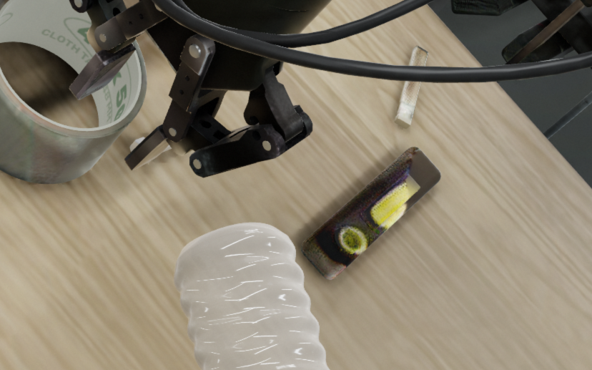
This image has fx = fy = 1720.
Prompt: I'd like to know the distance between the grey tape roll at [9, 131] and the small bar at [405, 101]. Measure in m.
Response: 0.271

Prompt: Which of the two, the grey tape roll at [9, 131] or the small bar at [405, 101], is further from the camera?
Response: small bar

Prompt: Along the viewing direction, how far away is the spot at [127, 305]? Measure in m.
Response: 0.837

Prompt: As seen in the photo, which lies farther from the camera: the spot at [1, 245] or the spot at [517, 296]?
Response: spot at [517, 296]

